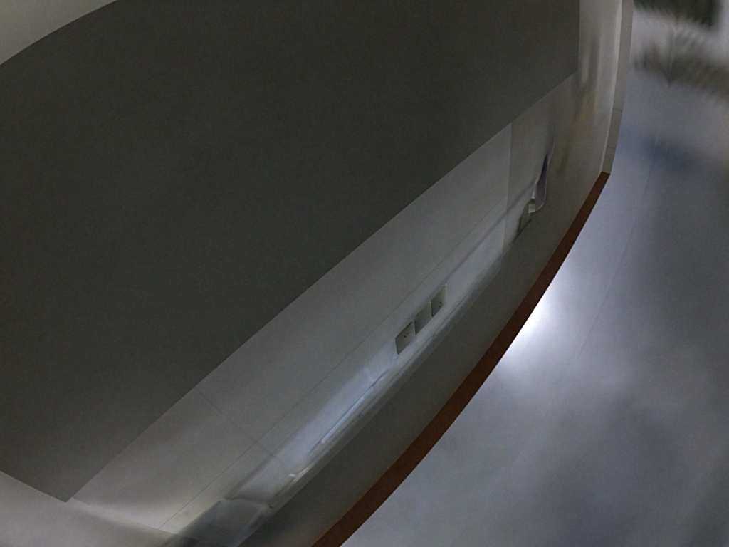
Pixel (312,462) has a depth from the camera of 1.1 m.
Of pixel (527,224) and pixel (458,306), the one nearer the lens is pixel (458,306).
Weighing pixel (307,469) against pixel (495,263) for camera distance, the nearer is pixel (307,469).
